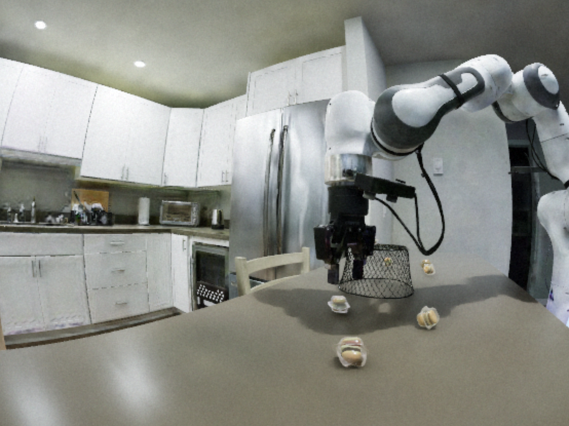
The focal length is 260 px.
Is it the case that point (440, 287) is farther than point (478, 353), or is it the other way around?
point (440, 287)

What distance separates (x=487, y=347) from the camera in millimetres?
240

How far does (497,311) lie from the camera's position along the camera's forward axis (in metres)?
0.346

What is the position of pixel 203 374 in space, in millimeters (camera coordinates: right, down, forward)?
(-90, 177, 237)

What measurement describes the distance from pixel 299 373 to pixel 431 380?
0.486 feet

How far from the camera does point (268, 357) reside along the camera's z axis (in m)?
0.286

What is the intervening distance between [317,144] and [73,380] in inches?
56.11

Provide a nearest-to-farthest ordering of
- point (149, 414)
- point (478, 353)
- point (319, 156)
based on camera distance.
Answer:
point (149, 414)
point (478, 353)
point (319, 156)

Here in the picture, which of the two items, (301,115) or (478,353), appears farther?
(301,115)

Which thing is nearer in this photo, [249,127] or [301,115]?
[301,115]

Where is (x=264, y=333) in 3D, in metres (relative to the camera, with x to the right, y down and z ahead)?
(-0.032, 0.180, 0.359)

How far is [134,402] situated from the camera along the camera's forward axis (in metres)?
0.164

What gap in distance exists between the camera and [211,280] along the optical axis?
2047 mm

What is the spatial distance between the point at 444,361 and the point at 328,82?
167.4cm

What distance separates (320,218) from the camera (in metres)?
1.388

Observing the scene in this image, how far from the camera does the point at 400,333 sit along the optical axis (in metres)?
0.338

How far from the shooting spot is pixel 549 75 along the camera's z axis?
10.73 inches

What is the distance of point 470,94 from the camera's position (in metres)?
0.326

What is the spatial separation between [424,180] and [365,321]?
1.688m

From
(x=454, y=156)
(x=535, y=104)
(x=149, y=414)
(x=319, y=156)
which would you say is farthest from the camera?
(x=454, y=156)

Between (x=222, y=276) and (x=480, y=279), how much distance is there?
1.773m

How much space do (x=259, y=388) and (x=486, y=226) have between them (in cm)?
194.2

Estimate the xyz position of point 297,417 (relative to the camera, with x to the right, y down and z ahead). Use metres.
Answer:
(0.008, 0.178, 0.176)
